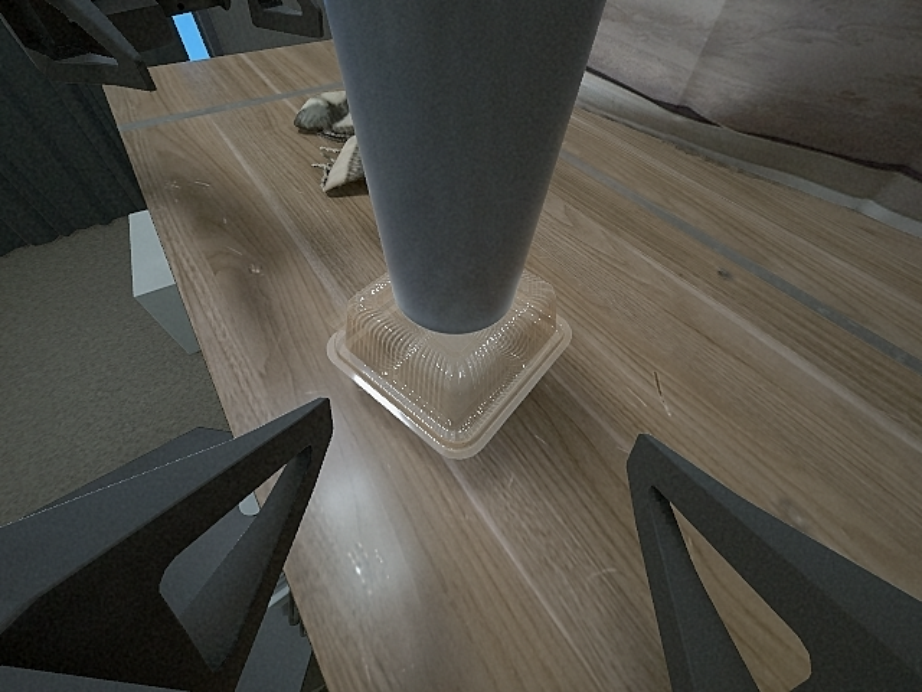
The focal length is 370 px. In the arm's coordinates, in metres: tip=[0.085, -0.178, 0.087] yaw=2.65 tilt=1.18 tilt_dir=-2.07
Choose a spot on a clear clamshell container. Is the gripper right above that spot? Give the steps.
Clear clamshell container: at (445, 384)
Spot straight below the gripper: (462, 522)
Offset right in the image ≈ -0.016 m
Offset up in the image ≈ 0.046 m
Image right, in the arm's axes = (cos(yaw), sin(yaw)) = (cos(2.65), sin(2.65)) = (-0.882, 0.472)
Image up, in the arm's axes = (-sin(yaw), cos(yaw)) = (-0.472, -0.882)
Move = offset right * image right + offset up * image up = -0.016 * (-0.882, 0.472) + 0.046 * (-0.472, -0.882) = (-0.008, -0.048) m
Goal = tip + move = (0.085, -0.178) + (-0.008, -0.048) = (0.077, -0.226) m
Length of the move = sqrt((-0.008)^2 + (-0.048)^2) = 0.049 m
Lined up (within 0.02 m)? 0.049 >= 0.02, so no
